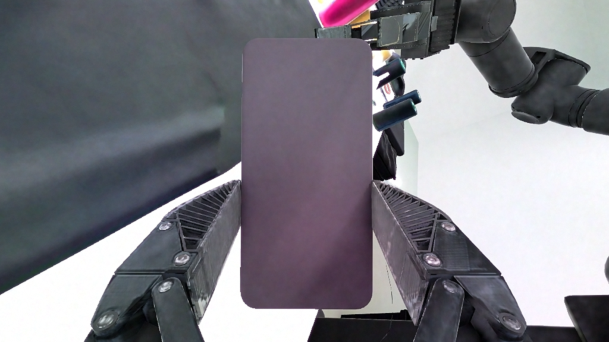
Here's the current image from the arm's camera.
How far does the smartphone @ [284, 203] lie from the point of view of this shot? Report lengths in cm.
Estimated at 14.2 cm.
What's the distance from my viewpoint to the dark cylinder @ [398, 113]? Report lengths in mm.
Roughly 659 mm from the viewpoint.
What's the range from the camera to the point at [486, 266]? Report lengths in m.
Estimated at 0.081 m.
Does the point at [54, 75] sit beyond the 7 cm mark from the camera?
yep
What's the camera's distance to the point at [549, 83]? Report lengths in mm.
497 mm or so.
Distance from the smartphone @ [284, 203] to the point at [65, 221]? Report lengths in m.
I'd say 0.126 m.
